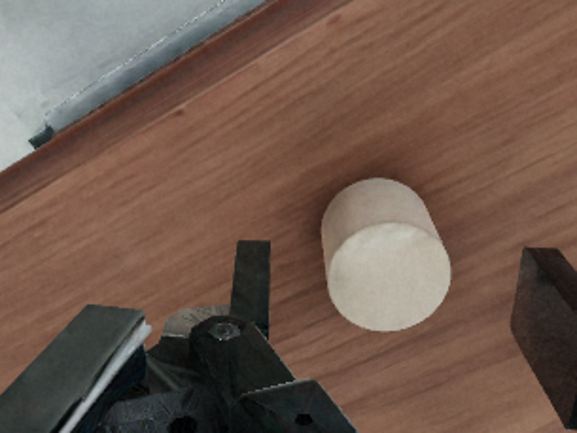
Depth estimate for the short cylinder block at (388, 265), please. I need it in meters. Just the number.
0.171
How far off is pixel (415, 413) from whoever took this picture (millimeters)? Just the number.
224
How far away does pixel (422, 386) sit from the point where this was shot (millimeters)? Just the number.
220
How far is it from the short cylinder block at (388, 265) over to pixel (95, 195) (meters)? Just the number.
0.080
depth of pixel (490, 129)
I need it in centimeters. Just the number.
19.1
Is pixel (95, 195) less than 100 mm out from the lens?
No
